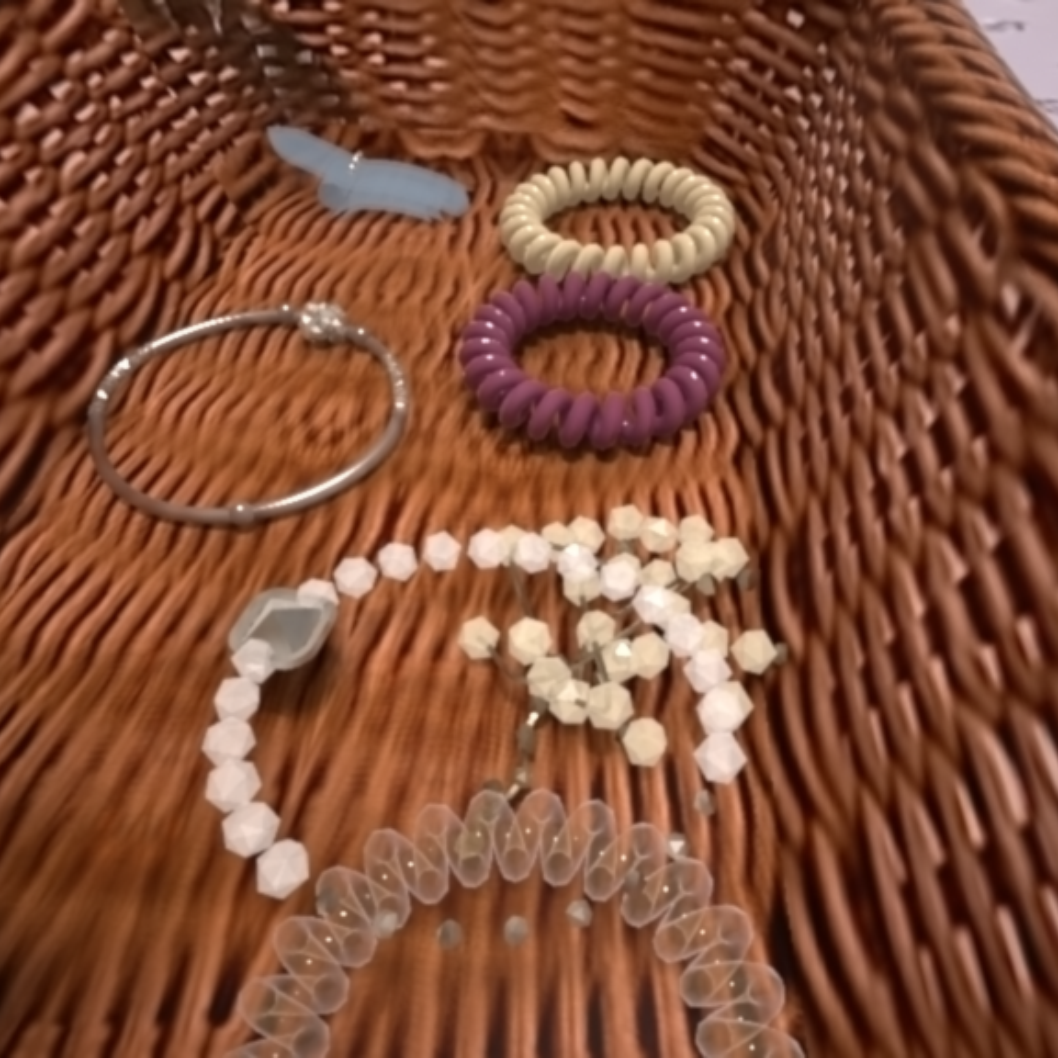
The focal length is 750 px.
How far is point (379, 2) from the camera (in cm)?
19.0
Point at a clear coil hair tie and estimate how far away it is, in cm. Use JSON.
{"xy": [741, 1024], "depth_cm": 7.3}
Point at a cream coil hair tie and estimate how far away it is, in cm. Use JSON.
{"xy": [520, 236], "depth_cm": 17.2}
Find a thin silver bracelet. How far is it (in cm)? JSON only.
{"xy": [320, 324], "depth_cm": 15.5}
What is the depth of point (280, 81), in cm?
19.8
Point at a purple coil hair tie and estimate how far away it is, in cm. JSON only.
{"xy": [686, 393], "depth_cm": 13.9}
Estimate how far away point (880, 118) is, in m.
0.137
